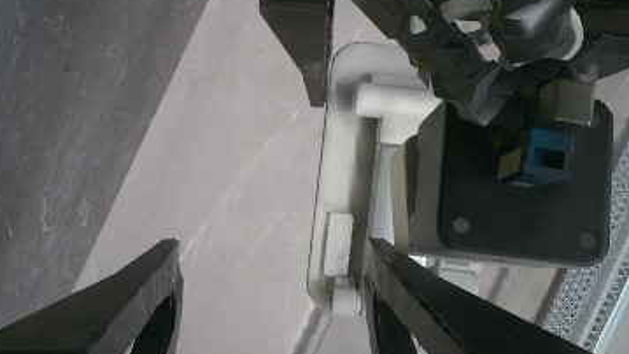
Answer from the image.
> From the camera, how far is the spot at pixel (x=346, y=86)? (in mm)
Roughly 240 mm
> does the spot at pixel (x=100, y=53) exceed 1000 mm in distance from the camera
No
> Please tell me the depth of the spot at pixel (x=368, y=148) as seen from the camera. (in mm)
Roughly 242 mm
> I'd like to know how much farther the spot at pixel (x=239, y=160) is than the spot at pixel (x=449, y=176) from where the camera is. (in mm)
Roughly 455 mm
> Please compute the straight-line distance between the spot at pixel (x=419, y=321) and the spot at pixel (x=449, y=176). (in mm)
Roughly 29 mm
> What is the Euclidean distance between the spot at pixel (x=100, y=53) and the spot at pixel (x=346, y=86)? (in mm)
Roughly 220 mm
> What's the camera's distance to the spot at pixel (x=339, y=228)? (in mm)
Roughly 242 mm
